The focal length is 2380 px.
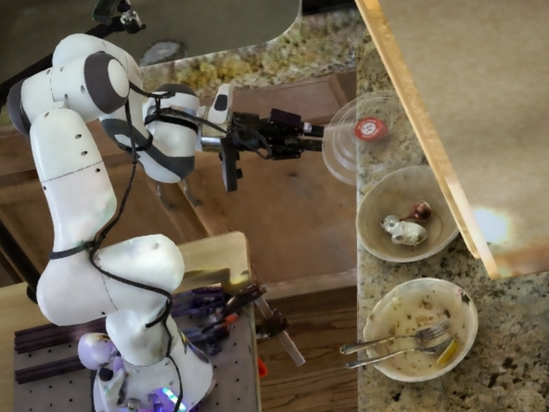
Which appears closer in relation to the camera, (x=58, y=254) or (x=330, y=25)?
(x=58, y=254)

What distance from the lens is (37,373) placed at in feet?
14.50

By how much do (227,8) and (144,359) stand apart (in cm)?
119.8

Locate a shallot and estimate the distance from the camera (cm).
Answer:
[417, 207], 429.9 cm

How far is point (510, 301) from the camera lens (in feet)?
13.70

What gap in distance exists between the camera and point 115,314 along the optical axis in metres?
4.11

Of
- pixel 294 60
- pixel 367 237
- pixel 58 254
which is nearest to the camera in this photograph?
pixel 58 254

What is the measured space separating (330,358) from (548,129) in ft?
6.84

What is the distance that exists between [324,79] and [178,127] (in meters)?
0.42

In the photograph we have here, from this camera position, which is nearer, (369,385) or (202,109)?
(369,385)

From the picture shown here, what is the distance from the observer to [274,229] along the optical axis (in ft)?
16.79

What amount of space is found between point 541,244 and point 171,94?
89.2 centimetres

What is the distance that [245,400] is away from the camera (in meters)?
4.27

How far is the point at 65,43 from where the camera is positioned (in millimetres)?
4131

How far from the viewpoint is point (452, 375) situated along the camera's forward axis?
412.7 centimetres

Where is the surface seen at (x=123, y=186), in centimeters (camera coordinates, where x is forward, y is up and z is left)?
(499.6, 4.2, 31.6)

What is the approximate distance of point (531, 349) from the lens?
410.5cm

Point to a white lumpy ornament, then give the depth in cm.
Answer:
(414,238), 427.0 cm

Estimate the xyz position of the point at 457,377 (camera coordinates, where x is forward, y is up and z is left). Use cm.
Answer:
(412.1, -29.6, -31.7)

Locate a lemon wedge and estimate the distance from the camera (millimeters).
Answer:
[449, 353], 4136 millimeters
